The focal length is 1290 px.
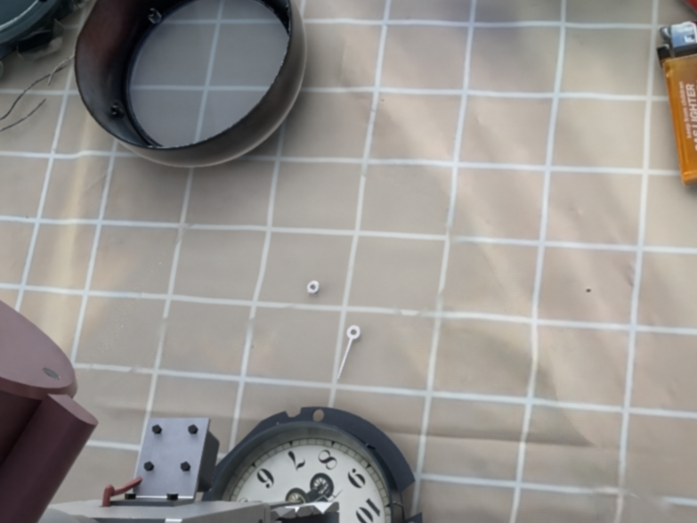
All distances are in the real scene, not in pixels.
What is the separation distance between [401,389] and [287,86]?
0.18 metres

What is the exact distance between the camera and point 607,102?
706 mm

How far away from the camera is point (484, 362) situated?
685mm

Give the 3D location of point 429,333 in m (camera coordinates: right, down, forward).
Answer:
(0.044, 0.039, 0.699)

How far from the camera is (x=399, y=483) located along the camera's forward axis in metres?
0.66

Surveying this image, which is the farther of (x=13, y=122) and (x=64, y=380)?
(x=13, y=122)

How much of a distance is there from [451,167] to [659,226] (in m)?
0.12

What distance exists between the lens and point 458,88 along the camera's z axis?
2.416ft

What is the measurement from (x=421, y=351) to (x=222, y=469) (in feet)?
0.40

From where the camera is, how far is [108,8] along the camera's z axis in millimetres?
782

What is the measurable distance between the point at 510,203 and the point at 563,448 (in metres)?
0.14

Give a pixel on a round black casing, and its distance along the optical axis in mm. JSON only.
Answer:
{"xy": [190, 53], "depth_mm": 794}

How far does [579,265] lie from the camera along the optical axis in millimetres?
684

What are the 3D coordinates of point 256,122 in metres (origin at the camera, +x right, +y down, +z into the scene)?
(-0.051, -0.077, 0.727)

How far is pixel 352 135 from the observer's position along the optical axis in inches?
29.48

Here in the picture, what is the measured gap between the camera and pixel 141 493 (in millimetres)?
519

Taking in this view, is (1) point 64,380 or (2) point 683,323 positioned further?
(2) point 683,323

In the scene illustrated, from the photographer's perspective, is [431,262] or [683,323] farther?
[431,262]
